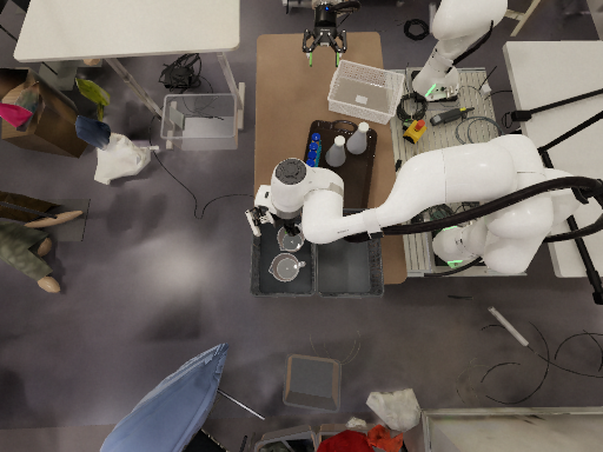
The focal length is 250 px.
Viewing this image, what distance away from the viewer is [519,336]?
1.687m

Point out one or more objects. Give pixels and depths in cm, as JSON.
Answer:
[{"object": "conical flask", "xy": [357, 145], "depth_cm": 99.8}, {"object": "white plastic basket", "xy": [355, 99], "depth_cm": 111.8}, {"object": "emergency stop button", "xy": [419, 128], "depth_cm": 114.7}, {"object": "measuring jug", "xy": [287, 264], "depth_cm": 95.2}, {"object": "pole", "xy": [583, 252], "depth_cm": 94.4}]

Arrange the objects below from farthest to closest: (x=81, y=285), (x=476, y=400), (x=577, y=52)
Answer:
(x=81, y=285)
(x=476, y=400)
(x=577, y=52)

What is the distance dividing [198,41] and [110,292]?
5.758 ft

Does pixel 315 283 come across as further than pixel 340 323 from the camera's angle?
No

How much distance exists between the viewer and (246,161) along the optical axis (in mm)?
2026

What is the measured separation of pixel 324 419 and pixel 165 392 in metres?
1.172

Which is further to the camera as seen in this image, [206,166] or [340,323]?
[206,166]

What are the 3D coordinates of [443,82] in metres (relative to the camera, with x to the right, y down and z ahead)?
(0.666, -0.672, 1.155)

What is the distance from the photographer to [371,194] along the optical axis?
3.347ft

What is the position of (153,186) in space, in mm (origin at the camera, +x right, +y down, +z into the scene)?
(-1190, -318, 1981)

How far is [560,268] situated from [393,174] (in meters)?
0.726

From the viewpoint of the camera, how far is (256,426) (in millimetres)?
1607

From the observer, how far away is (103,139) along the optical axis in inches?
72.82

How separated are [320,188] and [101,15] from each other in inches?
60.88

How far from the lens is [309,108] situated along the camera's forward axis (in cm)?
111.2

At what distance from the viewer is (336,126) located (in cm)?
109.2

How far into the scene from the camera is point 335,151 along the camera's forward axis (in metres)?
0.956
